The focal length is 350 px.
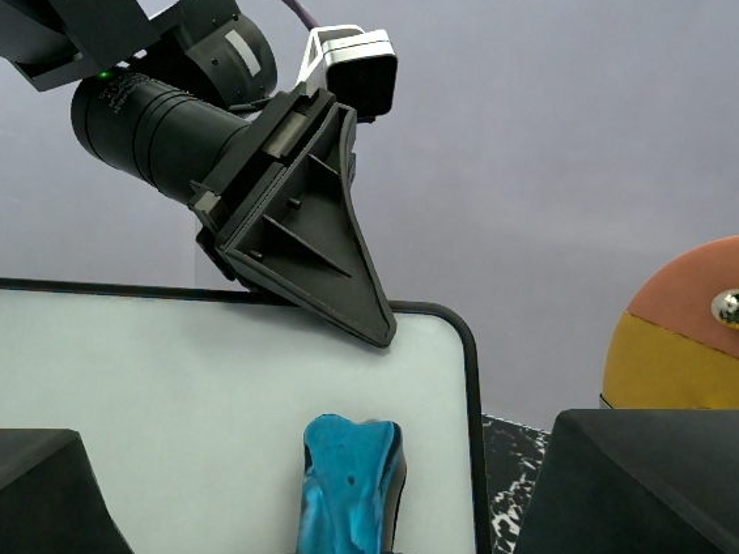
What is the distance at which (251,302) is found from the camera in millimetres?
162

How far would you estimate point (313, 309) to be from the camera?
0.153 metres

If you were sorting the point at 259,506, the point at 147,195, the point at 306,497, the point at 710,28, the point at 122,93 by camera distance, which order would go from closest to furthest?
the point at 306,497 → the point at 259,506 → the point at 122,93 → the point at 710,28 → the point at 147,195

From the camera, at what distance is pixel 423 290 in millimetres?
503

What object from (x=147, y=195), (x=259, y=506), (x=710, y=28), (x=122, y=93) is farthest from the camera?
(x=147, y=195)

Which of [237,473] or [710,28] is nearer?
[237,473]

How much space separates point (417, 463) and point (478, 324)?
14.52 inches

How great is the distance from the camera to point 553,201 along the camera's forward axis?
1.442ft

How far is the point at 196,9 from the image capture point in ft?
0.642

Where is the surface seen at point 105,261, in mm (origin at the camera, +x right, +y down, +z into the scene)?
(-409, -23, 524)

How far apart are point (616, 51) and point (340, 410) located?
0.489 m

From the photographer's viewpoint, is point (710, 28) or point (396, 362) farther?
point (710, 28)

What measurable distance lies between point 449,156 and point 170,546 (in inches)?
18.32

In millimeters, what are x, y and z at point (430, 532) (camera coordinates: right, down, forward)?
(23, 96, 133)

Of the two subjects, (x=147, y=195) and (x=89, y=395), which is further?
(x=147, y=195)

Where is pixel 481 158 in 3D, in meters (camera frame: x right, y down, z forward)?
(0.145, -0.153, 0.456)

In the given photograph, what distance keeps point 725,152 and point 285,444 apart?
0.513m

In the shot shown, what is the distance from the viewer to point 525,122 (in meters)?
0.435

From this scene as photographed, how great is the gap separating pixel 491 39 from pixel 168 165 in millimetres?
433

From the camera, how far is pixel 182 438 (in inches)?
5.51

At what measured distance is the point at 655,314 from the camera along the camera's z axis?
0.914 ft

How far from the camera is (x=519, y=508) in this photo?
1.032 feet

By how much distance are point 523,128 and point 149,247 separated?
1.974 ft
